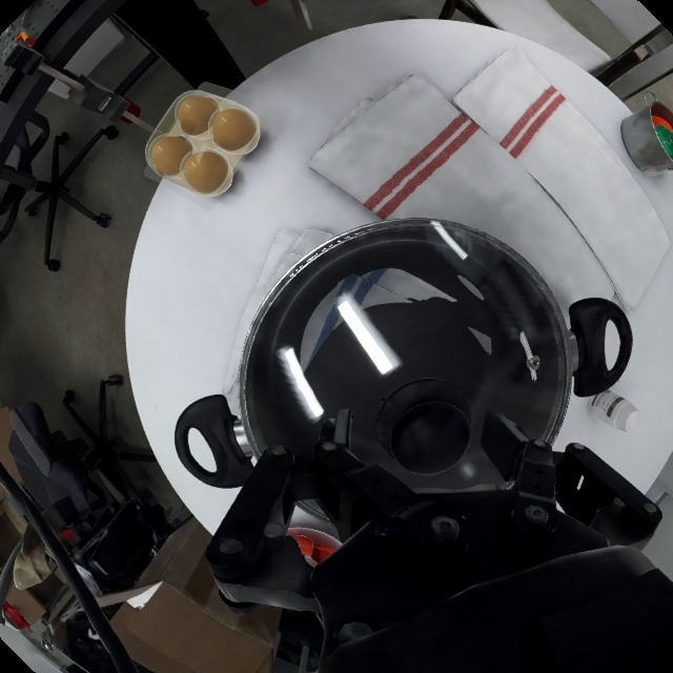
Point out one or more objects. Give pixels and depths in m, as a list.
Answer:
- white shaker bottle (611, 410): 0.251 m
- small silver pot (641, 163): 0.215 m
- desk chair (35, 447): 0.562 m
- black pot (210, 422): 0.216 m
- white towel (584, 184): 0.240 m

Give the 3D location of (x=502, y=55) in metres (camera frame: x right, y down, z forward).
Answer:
(0.187, -0.317, 0.212)

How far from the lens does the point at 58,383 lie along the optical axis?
1163mm

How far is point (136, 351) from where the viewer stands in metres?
0.328

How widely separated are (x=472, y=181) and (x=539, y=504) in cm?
28.8

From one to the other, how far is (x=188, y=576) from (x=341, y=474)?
0.583m

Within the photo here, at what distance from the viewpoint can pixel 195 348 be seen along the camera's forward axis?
1.048 feet

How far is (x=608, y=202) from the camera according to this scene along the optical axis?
0.241 metres

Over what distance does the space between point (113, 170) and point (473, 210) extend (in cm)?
140.7

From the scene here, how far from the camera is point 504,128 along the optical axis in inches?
9.49

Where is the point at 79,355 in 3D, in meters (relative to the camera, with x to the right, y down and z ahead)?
(-1.214, 0.092, 1.117)

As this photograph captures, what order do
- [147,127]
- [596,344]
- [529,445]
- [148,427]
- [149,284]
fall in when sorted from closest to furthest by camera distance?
[529,445] → [596,344] → [147,127] → [149,284] → [148,427]

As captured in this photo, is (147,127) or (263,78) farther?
(263,78)

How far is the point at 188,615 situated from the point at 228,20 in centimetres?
193.2

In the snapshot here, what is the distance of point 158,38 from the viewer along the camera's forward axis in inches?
7.02

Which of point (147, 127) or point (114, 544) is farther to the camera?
point (114, 544)

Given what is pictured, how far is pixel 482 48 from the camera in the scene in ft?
0.744

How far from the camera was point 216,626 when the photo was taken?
1.182ft
